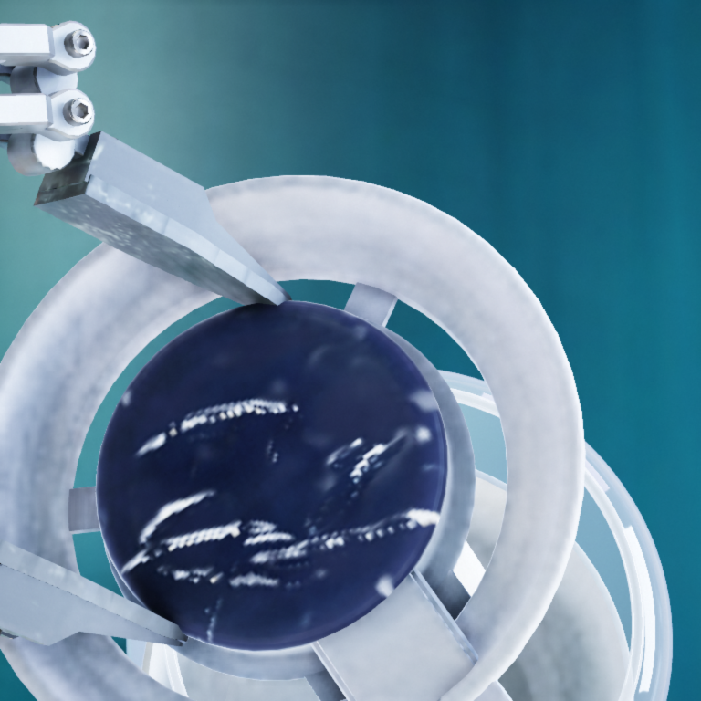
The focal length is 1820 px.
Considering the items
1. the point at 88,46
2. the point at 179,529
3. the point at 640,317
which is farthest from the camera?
the point at 640,317

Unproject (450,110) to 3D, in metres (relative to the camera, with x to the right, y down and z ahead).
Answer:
(0.043, -0.103, 0.785)

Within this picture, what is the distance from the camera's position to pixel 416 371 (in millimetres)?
378

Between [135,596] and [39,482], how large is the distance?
0.128 feet

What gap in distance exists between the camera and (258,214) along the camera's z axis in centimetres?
40.3

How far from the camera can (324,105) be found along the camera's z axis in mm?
785

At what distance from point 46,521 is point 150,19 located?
44.3 centimetres

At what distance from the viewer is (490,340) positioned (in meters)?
0.39

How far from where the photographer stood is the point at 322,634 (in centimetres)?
36.4

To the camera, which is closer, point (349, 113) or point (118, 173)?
point (118, 173)

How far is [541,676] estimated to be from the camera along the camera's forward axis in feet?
2.26

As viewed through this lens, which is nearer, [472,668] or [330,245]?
[472,668]

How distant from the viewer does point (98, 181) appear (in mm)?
357

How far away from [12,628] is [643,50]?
528 mm

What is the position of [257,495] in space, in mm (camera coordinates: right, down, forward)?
(-19, 30, 373)

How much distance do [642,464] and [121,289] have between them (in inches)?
14.48

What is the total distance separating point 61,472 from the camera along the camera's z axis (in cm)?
39.9
